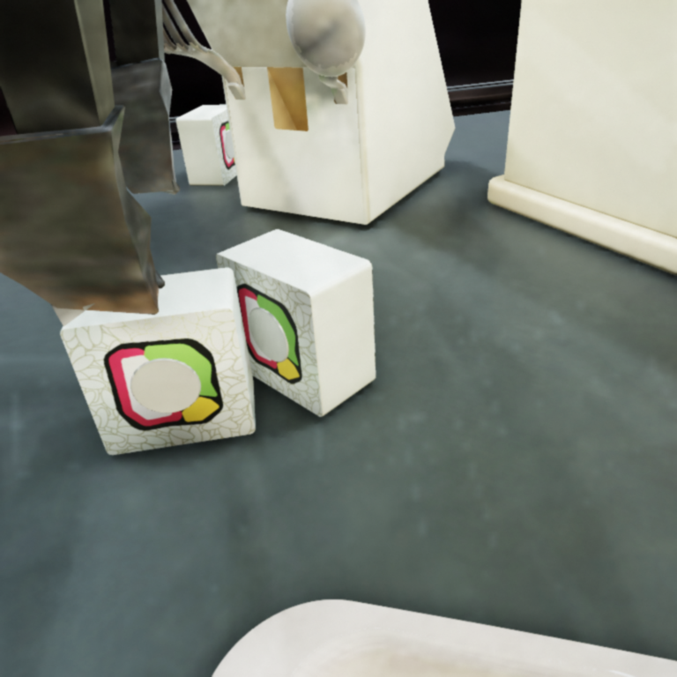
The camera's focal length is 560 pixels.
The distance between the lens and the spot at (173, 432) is 139 millimeters.
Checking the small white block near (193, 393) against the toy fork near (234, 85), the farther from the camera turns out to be the toy fork.
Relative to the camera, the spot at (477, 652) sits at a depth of 82 millimeters.
